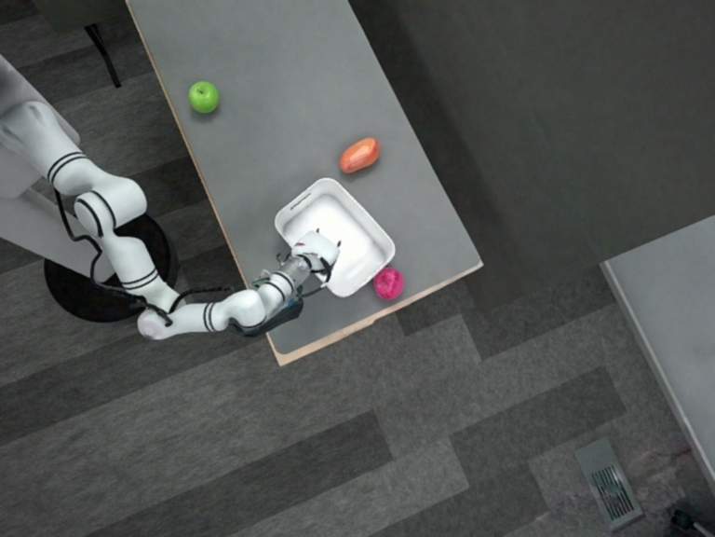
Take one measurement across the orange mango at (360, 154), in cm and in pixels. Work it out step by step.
Physical size ~ 12.1 cm
Opposite edges: (339, 165), (379, 145)
Size in the image = sqrt((379 - 339)**2 + (165 - 145)**2) = 45 px
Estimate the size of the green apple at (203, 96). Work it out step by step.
Physical size ~ 8.2 cm
Opposite edges: (203, 81), (203, 112)
Size in the image = 112 - 81 = 31 px
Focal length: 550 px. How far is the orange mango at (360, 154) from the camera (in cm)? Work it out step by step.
Distance = focal length * physical size / size in the image = 550 * 12.1 / 45 = 147.9 cm
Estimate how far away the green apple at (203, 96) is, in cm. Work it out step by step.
Distance = focal length * physical size / size in the image = 550 * 8.2 / 31 = 145.5 cm
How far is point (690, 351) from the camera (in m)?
2.037
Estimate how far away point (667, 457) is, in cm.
222.7
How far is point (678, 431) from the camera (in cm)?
225.1
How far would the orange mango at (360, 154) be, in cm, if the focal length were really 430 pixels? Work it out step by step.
Distance = focal length * physical size / size in the image = 430 * 12.1 / 45 = 115.6 cm
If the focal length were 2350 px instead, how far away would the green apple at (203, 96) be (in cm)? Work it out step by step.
Distance = focal length * physical size / size in the image = 2350 * 8.2 / 31 = 621.6 cm
